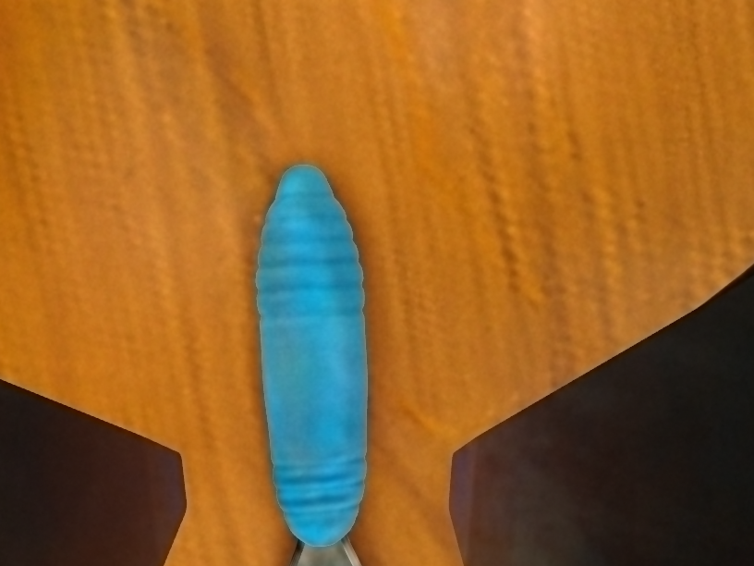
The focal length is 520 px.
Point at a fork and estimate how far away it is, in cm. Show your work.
Location: (315, 270)
Endpoints: (263, 381), (367, 376)
Size in the image = sqrt((367 - 263)**2 + (381 - 376)**2) = 104 px
Physical size ~ 2.2 cm
Distance from the camera = focal length * physical size / size in the image = 520 * 2.2 / 104 = 11.0 cm
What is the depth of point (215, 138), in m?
0.121
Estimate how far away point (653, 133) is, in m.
0.121
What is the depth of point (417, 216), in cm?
12.2
